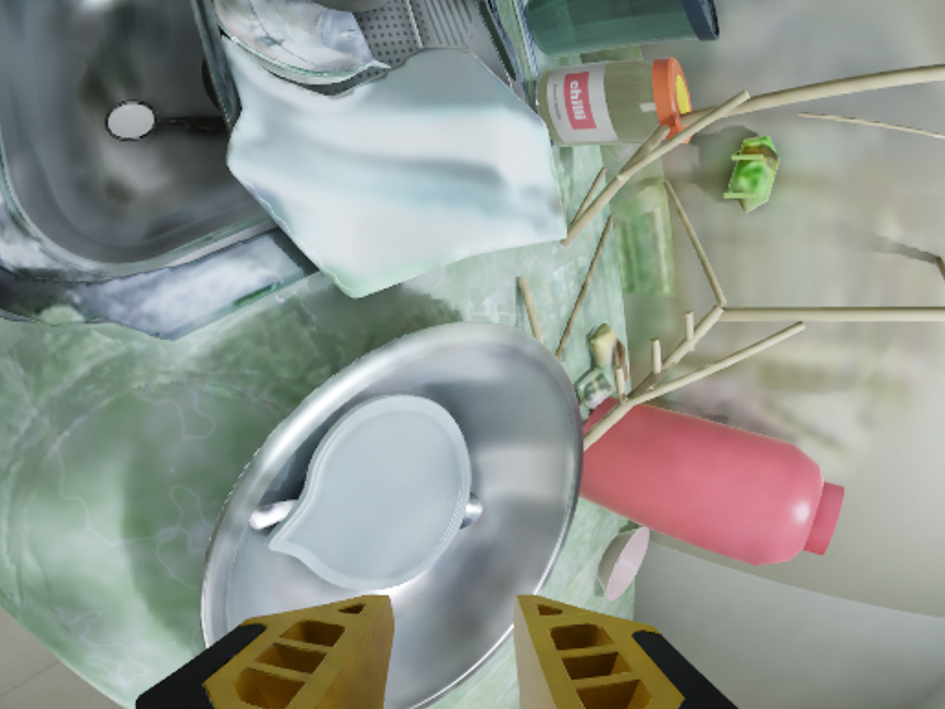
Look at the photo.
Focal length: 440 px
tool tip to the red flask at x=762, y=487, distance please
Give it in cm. 33.5 cm
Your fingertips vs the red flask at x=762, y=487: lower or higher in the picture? Lower
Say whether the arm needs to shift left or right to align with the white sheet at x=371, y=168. Left
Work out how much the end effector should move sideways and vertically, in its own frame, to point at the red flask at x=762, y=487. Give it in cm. Right: 25.0 cm, down: 10.6 cm
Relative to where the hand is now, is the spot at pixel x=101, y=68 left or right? Left
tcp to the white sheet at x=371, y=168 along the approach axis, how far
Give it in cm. 15.6 cm
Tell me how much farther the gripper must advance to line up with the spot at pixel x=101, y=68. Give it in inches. 6.7 in
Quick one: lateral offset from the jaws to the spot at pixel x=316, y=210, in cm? Left: 7.0 cm
